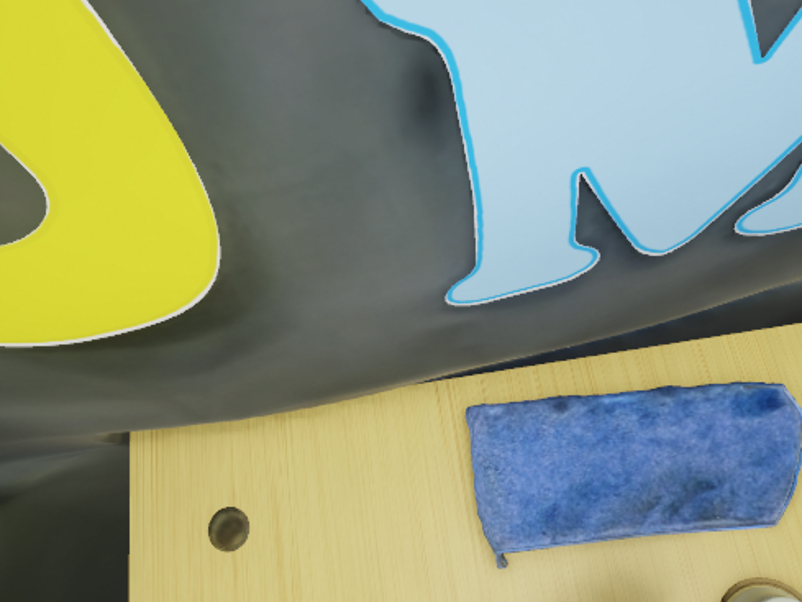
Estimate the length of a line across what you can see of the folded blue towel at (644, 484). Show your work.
True size ≈ 17.1 cm
Edge pixels: (633, 390), (650, 536)
Apparent size = sqrt((650 - 633)^2 + (536 - 390)^2) = 147 px
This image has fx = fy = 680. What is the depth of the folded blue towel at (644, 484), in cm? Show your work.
Depth = focal length * true size / apparent size = 680 * 17.1 / 147 = 79.1 cm
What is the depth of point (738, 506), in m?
0.789
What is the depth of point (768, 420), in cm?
77.9
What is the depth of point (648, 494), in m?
0.801
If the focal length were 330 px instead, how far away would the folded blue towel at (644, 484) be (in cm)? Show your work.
Depth = focal length * true size / apparent size = 330 * 17.1 / 147 = 38.4 cm
